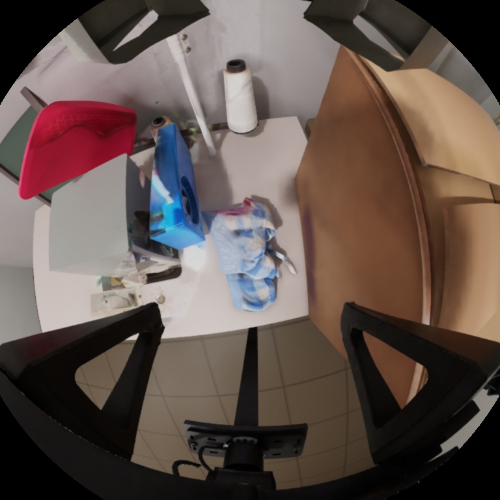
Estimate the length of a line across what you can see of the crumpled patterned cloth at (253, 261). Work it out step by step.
Actual size ≈ 21.9 cm
Edge pixels: (233, 208), (270, 304)
Apparent size = √((270 − 233)² + (304 − 208)²) = 103 px
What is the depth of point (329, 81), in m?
0.165
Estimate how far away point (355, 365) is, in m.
0.069
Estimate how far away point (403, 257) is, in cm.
11.6
